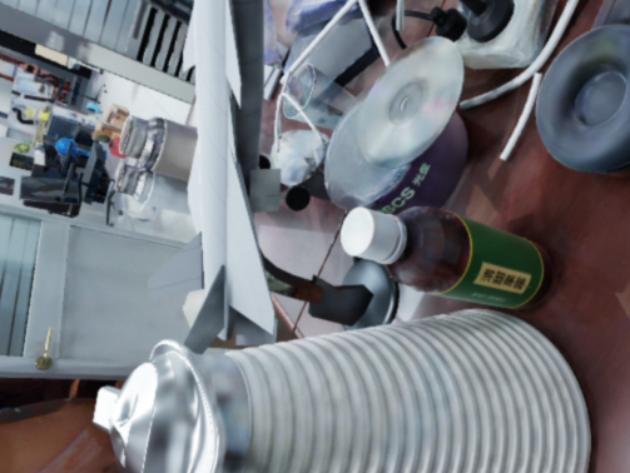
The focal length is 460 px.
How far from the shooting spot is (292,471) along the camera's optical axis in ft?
0.68

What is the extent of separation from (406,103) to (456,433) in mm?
280

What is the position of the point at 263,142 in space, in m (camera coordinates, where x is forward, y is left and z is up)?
(0.796, 0.087, 0.161)

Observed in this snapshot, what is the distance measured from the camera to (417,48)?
41.1cm

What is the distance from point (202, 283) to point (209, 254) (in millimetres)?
72

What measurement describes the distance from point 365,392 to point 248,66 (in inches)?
8.92

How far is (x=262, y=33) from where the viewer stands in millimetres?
322

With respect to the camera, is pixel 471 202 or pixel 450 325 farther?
pixel 471 202

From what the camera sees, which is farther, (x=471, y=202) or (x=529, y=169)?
(x=471, y=202)

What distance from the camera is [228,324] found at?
40.7 centimetres

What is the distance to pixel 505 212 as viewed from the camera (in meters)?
0.38

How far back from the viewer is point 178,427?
0.19m

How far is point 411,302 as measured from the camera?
44.2 cm

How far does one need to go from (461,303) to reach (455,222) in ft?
0.47

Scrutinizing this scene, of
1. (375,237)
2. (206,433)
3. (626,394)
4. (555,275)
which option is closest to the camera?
(206,433)

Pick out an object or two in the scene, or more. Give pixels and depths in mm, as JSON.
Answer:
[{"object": "brown bottle", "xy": [501, 270], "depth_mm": 293}, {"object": "white ribbed kettle", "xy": [392, 404], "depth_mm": 234}, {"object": "grey model airplane", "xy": [241, 189], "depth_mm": 324}, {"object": "disc", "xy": [431, 94], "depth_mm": 381}, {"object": "metallic flask", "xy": [164, 153], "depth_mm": 620}]

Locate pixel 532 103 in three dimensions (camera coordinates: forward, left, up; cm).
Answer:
(36.8, -17.7, 10.8)

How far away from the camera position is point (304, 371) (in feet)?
0.76
